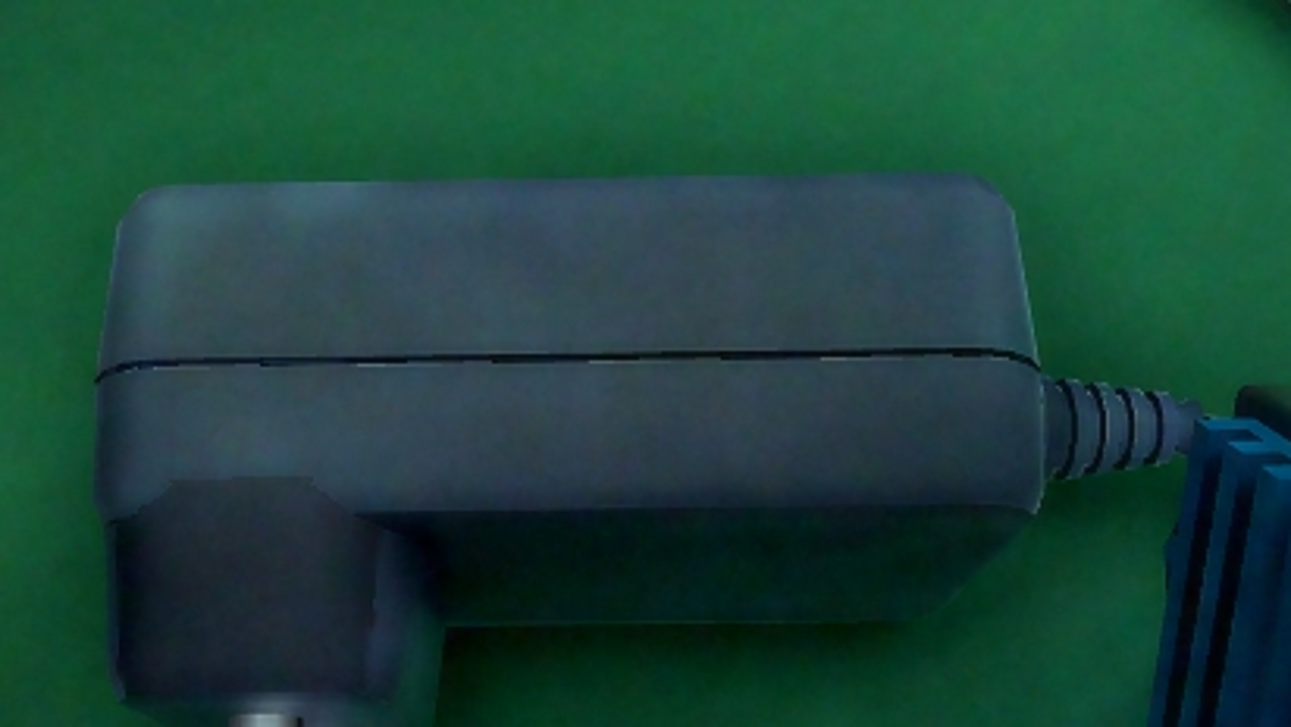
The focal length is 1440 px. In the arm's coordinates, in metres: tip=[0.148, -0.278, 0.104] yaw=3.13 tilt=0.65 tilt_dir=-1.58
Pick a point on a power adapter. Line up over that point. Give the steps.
Power adapter: pixel (299, 506)
Spot straight below the gripper: (543, 690)
Error right in the picture ≈ -0.014 m
Error up in the picture ≈ 0.006 m
Picture right, in the arm's axes = (cos(yaw), sin(yaw)) = (cos(3.13), sin(3.13)) = (-1.000, 0.012)
Picture up, in the arm's axes = (-sin(yaw), cos(yaw)) = (-0.012, -1.000)
Move = error right × picture right + error up × picture up = -0.014 × (-1.000, 0.012) + 0.006 × (-0.012, -1.000) = (0.014, -0.006) m
New position = tip + move = (0.148, -0.278) + (0.014, -0.006) = (0.162, -0.284) m
Length of the move = √(0.014² + (-0.006)²) = 0.015 m
Lined up before moving (within 0.02 m)? 0.015 < 0.02, so yes
